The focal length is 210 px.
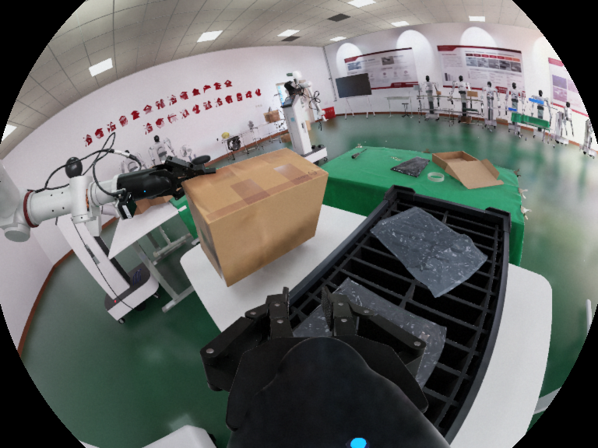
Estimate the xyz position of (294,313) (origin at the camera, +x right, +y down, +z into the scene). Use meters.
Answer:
(-0.007, 0.149, 0.332)

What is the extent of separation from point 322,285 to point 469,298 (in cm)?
27.6

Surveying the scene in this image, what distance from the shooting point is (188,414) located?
2.488 feet

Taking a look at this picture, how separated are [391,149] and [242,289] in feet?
4.448

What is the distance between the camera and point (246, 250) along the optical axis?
1.529 ft

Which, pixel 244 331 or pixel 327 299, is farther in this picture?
pixel 327 299

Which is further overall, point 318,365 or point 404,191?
point 404,191

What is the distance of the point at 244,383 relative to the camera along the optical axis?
0.063 m

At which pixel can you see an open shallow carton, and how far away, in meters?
[459, 166], 0.860 meters

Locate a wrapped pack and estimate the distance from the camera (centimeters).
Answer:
(419, 163), 104.4 centimeters

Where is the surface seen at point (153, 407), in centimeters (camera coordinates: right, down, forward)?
(-94.0, 118.6, 76.6)

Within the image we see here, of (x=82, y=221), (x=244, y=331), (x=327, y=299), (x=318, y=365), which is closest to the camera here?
(x=318, y=365)

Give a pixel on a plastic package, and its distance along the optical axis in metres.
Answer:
[441, 274], 0.281 metres

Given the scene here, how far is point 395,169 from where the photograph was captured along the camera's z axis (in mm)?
1055

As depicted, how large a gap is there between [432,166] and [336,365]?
126.9cm

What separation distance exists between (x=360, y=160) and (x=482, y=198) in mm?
803

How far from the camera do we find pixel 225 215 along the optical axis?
0.363m

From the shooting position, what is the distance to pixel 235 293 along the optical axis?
22.37 inches

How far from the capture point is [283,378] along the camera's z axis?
60 millimetres

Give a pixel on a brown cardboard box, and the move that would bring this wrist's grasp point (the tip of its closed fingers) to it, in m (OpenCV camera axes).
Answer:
(240,225), offset (-0.120, -0.067, 0.204)

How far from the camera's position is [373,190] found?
3.255 ft
